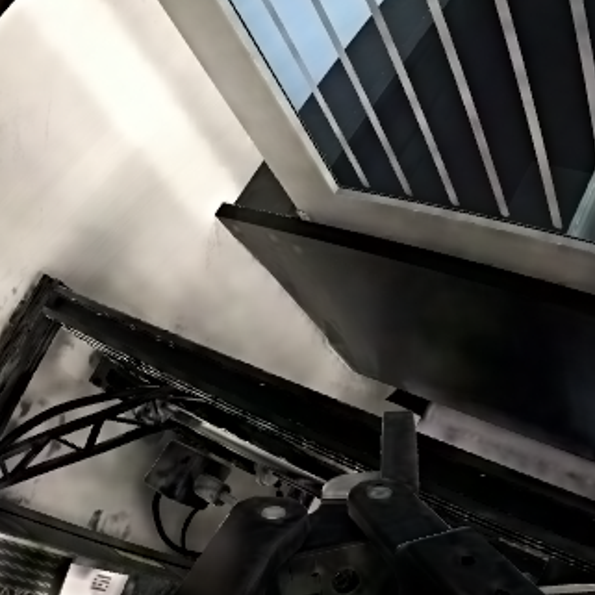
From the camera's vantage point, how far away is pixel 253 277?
0.596m

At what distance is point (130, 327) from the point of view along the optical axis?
36.5 cm

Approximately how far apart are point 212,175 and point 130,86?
104 mm

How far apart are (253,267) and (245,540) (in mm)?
492

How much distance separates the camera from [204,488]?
0.524 m

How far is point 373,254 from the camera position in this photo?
1.477ft

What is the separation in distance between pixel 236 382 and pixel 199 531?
1.170 ft

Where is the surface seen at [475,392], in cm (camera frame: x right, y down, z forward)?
(15.3, 8.1, 58.4)

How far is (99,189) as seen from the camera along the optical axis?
18.06 inches

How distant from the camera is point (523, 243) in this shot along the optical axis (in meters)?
0.367

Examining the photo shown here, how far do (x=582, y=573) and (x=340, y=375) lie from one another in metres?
0.460

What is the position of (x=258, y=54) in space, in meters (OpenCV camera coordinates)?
(-0.024, -0.131, 0.364)

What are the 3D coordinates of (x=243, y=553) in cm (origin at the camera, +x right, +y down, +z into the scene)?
(-0.9, 3.9, 10.3)

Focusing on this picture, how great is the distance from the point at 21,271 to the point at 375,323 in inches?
11.12

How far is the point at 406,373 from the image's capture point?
2.119 ft

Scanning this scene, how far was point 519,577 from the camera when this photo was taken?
8.4cm

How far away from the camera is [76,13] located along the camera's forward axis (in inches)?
16.04
